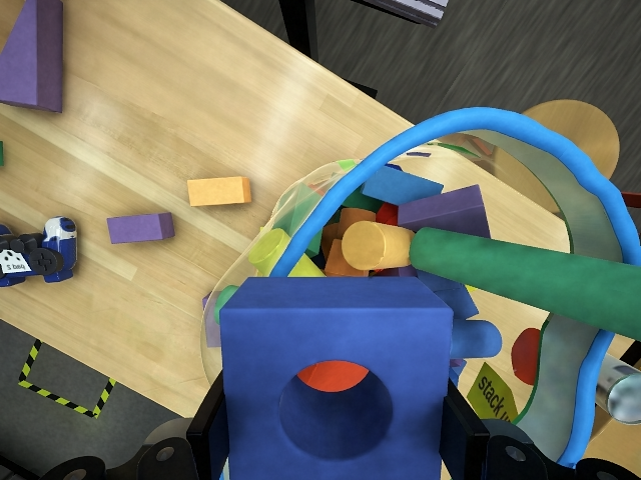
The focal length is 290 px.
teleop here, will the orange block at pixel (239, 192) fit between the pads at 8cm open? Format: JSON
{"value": true}
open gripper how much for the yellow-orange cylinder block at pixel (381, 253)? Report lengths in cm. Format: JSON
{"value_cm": 3.5}
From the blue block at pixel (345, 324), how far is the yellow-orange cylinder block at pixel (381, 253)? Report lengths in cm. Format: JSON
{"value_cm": 13.0}
